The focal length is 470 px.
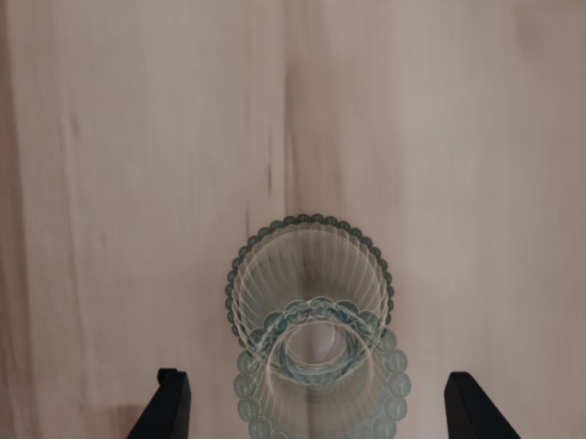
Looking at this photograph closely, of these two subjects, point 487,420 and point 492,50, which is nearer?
point 487,420

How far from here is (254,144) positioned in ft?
0.632

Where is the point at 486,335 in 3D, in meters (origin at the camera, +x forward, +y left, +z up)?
(0.198, -0.081, -0.049)

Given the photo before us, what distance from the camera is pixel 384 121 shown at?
19.2 centimetres

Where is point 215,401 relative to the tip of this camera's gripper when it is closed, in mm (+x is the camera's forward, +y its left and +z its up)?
(87, 39, -38)

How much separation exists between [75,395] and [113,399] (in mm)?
16

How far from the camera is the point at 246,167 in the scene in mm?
193

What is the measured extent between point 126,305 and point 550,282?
0.177 m

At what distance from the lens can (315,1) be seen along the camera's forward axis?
0.189 meters

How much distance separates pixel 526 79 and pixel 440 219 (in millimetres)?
66

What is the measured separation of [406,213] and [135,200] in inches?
4.39

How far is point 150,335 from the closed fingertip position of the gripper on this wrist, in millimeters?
108

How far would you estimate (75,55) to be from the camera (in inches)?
7.49

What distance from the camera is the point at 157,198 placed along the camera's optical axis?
19.4cm

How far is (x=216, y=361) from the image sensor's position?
0.199m

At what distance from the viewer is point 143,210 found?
0.195 m

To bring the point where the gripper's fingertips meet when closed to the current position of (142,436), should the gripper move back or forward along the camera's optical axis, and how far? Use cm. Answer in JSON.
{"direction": "back", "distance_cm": 1.9}

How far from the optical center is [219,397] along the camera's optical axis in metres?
0.200

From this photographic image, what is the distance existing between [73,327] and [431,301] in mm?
150

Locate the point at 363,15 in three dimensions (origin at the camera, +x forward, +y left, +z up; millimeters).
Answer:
(189, -28, 82)

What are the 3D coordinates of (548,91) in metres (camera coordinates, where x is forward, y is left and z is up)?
(0.191, -0.104, 0.052)

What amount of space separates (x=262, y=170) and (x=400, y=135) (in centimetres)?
5.8

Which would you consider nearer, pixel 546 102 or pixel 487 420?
pixel 487 420

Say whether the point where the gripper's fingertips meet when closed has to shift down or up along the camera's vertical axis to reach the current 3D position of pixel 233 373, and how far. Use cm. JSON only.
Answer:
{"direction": "down", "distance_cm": 2.6}

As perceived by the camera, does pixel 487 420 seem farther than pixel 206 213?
No
